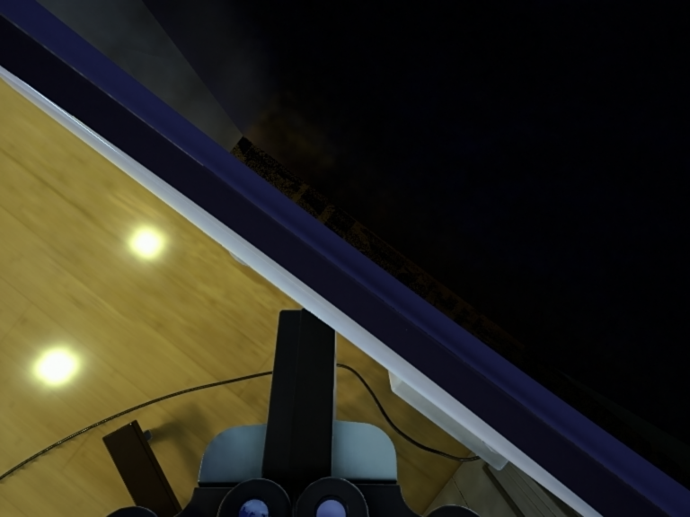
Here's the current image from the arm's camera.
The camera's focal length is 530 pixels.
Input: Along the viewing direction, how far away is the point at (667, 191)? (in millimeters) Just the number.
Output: 243
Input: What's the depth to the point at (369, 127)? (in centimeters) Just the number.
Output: 48.2
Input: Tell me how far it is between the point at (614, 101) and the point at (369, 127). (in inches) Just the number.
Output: 11.4
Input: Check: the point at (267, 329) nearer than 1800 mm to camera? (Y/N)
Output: Y
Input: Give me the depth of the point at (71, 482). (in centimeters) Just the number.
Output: 128.0
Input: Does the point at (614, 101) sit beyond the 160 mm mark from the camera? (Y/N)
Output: Y
